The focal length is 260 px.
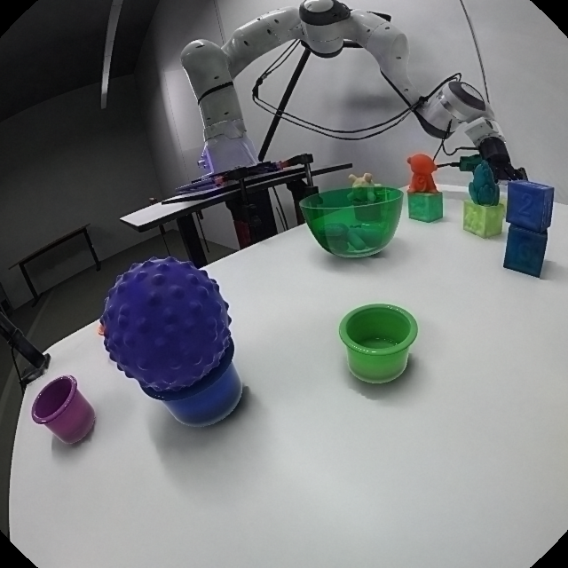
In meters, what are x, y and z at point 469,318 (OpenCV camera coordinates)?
(0.171, 0.032, 0.196)

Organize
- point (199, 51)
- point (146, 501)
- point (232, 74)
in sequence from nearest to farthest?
point (146, 501), point (199, 51), point (232, 74)

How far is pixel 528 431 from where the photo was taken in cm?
9.0

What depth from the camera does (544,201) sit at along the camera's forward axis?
177 millimetres

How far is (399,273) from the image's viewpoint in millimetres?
293

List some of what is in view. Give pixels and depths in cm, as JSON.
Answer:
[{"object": "green cup", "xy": [373, 334], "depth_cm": 19.8}, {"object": "lime block", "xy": [488, 221], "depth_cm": 31.7}, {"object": "dark blue block", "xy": [525, 251], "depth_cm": 21.4}, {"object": "blue block toy", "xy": [537, 212], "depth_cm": 18.9}, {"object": "purple ball", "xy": [173, 327], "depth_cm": 11.7}, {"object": "green bowl", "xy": [341, 221], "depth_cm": 29.5}]

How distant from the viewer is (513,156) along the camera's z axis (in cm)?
51.6

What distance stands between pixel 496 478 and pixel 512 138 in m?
0.92

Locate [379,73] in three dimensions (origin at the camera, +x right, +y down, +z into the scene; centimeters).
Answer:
(37.0, -81.7, 72.1)

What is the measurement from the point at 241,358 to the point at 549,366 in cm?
26.5

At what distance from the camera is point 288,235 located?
1.668 feet

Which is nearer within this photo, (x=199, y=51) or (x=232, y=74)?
(x=199, y=51)

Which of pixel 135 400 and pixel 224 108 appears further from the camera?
pixel 224 108

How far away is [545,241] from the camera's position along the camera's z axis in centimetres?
18.7

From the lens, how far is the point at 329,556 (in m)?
0.07

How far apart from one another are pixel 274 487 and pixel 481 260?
13.68 inches

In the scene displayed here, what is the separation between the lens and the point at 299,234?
1.641 ft

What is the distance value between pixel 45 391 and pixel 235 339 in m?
0.20
